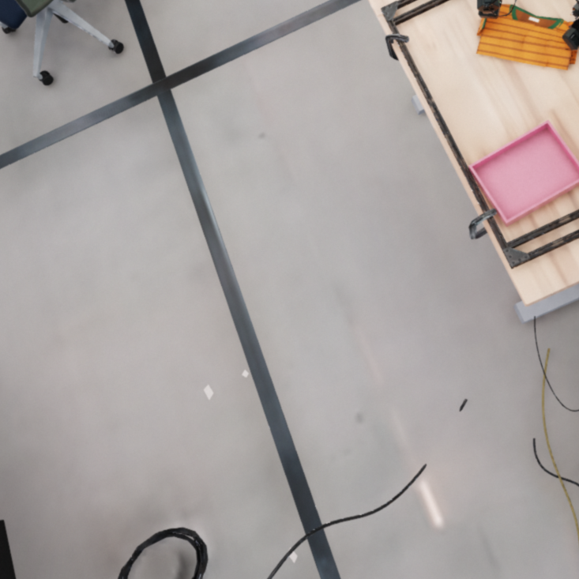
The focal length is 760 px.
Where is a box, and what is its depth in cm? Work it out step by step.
Position in the image: (523, 164)
Opposite edges: (486, 197), (569, 149)
Size in the image = sqrt((569 - 486)^2 + (197 - 149)^2) = 96 px
Actual size ≈ 28.7 cm
Depth = focal length * actual size / size in the image = 760 * 28.7 / 96 = 227.2 cm
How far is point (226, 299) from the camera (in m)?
3.291
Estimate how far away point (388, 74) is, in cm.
342.0
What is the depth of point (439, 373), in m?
3.012
